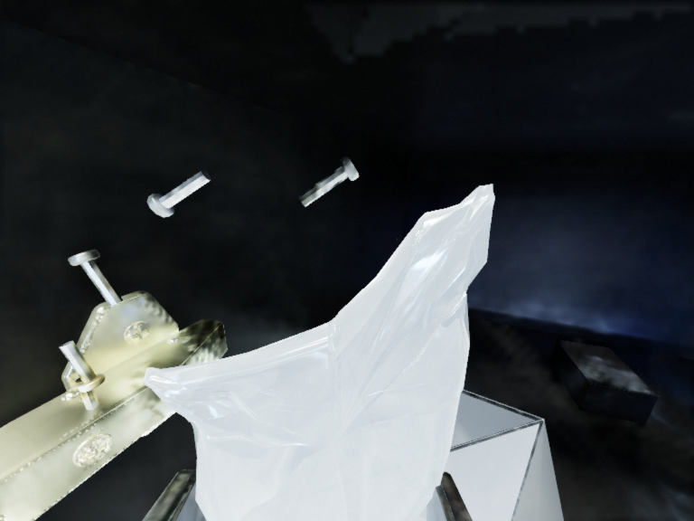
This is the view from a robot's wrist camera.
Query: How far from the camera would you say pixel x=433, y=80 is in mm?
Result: Roughly 94 millimeters.
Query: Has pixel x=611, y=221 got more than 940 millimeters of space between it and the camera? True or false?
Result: False.
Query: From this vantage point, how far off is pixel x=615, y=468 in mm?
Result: Roughly 284 millimeters.
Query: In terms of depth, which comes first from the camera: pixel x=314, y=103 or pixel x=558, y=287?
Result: Pixel x=314, y=103.
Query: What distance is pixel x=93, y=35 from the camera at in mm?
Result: Roughly 66 millimeters.
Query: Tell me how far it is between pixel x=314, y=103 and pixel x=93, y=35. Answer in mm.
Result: Roughly 81 millimeters.
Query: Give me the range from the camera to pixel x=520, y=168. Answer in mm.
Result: Roughly 470 millimeters.
